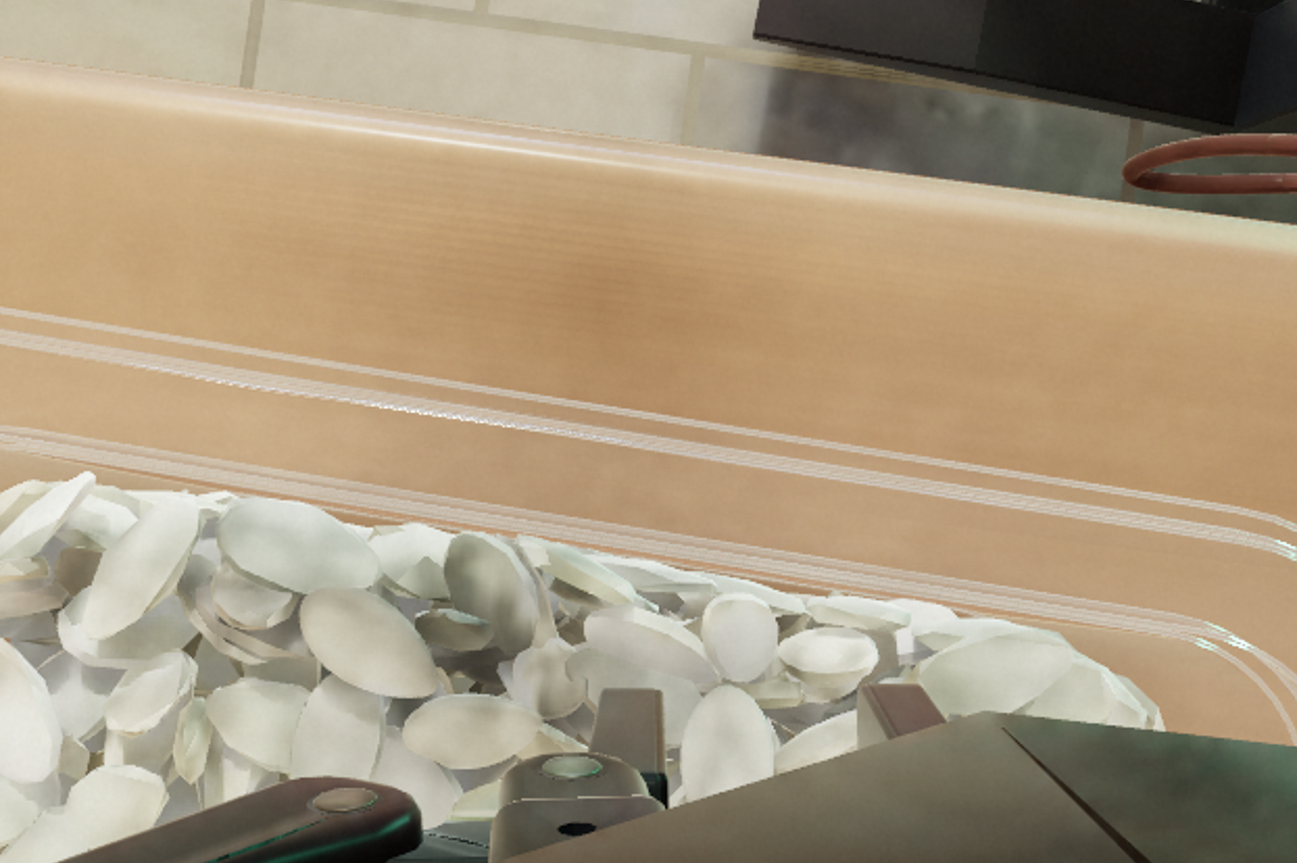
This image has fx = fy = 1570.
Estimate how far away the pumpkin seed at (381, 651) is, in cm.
17.7
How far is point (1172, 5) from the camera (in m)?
0.955
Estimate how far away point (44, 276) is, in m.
0.227
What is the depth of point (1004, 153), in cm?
110.3
